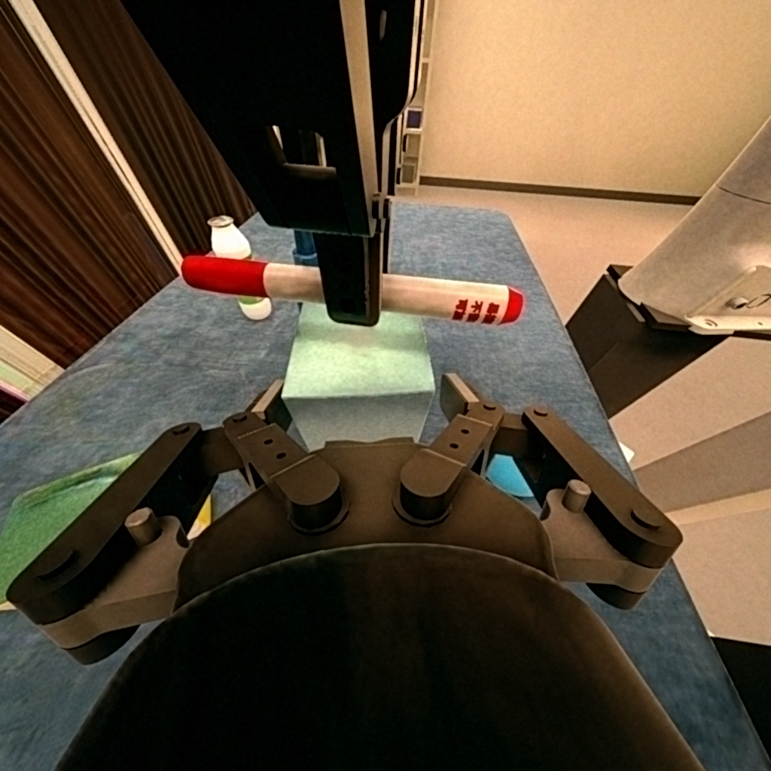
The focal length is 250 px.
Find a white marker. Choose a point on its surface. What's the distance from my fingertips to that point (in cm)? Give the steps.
Where the fingertips would meet: pixel (367, 387), depth ≈ 15.4 cm
White marker: pixel (508, 309), depth ≈ 10.1 cm
Ahead = object depth - fingertip depth = 10.1 - 15.4 = -5.3 cm
Right of the fingertips ≈ 6.0 cm
Down from the fingertips ≈ -3.1 cm
Distance = √(ahead² + right² + down²) = √((-5.3)² + 6.0² + (-3.1)²) = 8.6 cm
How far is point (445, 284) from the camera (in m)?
0.103
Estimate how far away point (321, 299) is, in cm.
10.9
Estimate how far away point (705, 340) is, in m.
0.396
